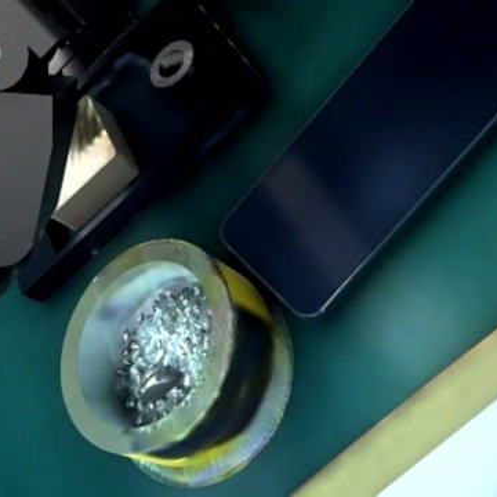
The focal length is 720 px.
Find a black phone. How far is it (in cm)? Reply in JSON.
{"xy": [376, 137], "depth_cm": 30.5}
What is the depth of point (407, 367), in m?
0.271
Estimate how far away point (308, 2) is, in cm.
37.4
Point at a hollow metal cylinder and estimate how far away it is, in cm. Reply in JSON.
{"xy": [187, 80], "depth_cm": 38.3}
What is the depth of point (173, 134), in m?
0.393
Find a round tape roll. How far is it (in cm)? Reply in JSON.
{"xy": [170, 309], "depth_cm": 34.1}
